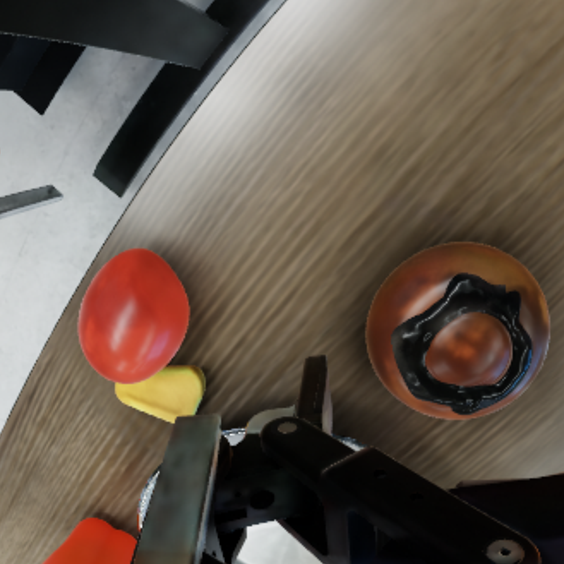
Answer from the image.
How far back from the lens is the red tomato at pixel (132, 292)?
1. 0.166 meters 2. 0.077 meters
1
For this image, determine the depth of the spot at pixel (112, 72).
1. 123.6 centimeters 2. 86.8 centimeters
2
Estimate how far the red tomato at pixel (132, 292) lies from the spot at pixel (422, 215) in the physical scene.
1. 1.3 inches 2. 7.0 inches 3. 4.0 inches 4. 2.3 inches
3
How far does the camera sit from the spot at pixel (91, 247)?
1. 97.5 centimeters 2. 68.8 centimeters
1
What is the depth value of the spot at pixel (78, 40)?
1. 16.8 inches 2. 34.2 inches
1
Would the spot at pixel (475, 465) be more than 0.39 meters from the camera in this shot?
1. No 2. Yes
1
